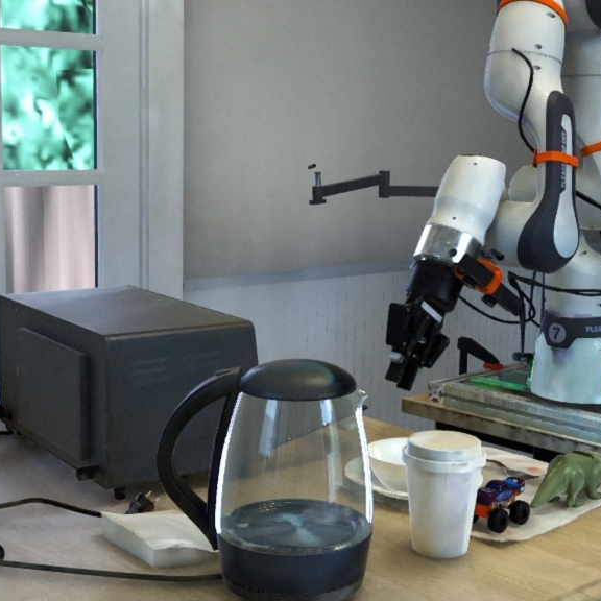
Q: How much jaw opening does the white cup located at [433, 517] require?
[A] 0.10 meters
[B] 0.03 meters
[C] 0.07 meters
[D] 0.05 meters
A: [C] 0.07 meters
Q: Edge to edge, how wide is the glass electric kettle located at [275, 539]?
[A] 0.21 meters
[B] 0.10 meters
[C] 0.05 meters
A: [A] 0.21 meters
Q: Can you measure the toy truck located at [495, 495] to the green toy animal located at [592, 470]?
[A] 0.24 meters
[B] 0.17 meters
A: [B] 0.17 meters
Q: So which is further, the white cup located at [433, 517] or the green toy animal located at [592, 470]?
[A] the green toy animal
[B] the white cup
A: [A] the green toy animal
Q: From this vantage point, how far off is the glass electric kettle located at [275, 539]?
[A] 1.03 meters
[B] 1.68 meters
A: [A] 1.03 meters
